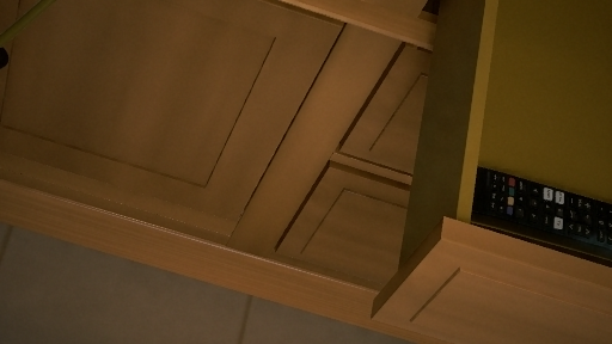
Input: What is the distance between the camera and point 560,298?
Output: 0.92 m, roughly.
Input: Any idea how far point 337,112 is from point 193,189?
Output: Approximately 0.25 m.
Input: Which one is closer to the lens, point 493,71 or point 337,112, in this image?
Output: That would be point 493,71.
Input: is point 7,309 nearer to camera compared to point 196,106
Yes or no?
Output: No
